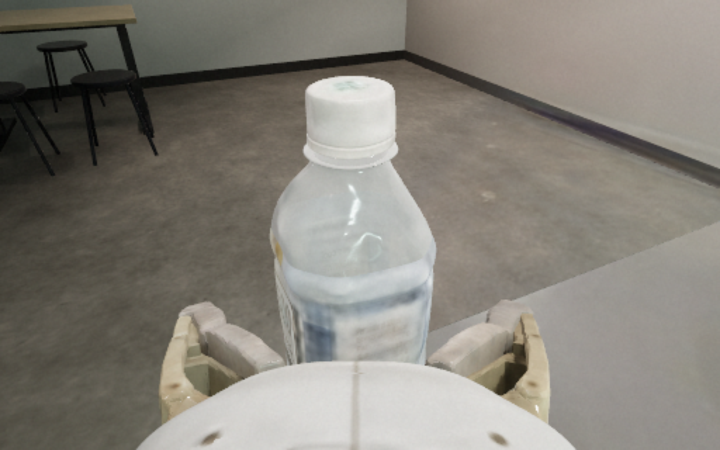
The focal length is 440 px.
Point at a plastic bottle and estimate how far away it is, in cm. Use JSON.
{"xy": [383, 301], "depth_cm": 15.6}
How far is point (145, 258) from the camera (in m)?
1.837
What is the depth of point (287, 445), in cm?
6.3
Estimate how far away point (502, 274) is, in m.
1.737
